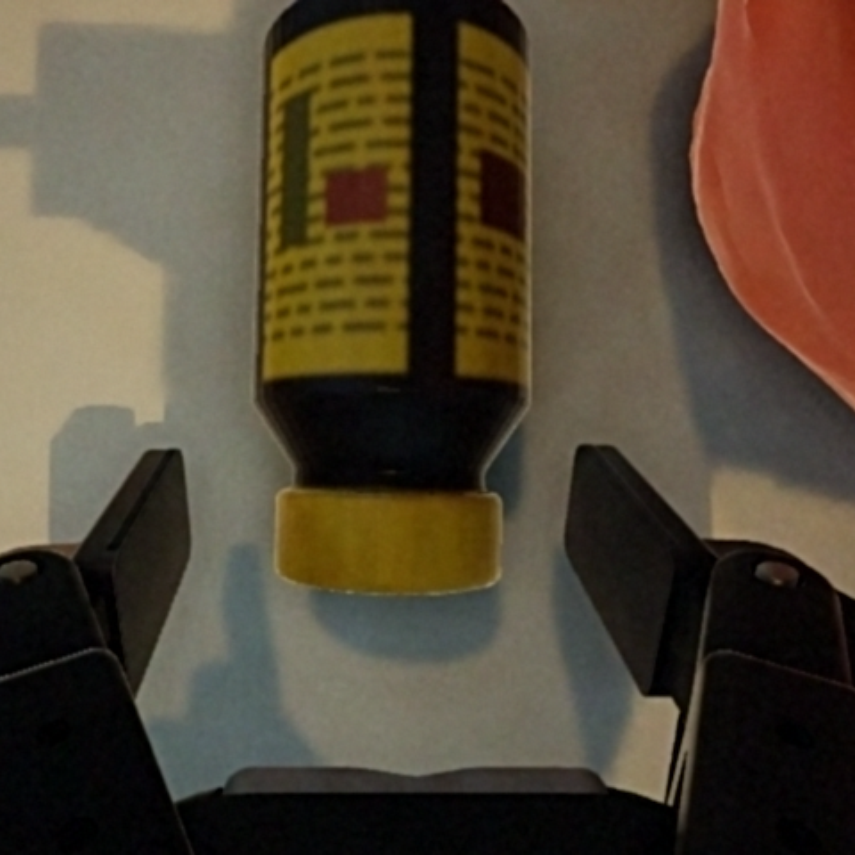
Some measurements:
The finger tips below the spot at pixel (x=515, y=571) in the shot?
No.
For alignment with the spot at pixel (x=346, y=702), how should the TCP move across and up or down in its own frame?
The offset is 0.006 metres left and 0.059 metres down.
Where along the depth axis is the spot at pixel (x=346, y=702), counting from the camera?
I'd say 0.153 metres.
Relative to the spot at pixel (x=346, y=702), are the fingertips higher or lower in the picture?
The fingertips are higher in the picture.
